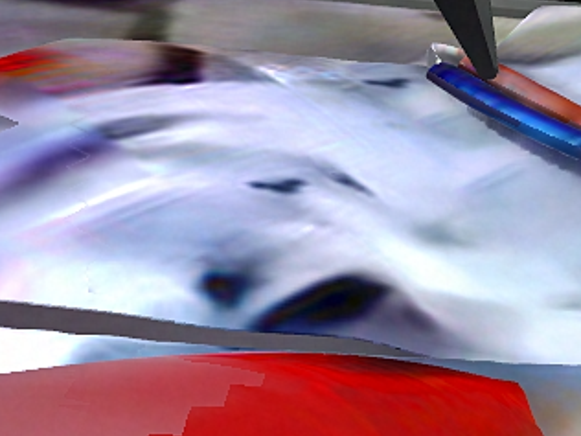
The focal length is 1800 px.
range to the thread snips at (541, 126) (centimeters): 51.7
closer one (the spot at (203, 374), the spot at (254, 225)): spot at (203, 374)
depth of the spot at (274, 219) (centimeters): 45.6
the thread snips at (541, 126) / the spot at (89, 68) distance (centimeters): 13.3
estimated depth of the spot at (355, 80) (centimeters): 54.7
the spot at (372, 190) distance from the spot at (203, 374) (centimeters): 17.1
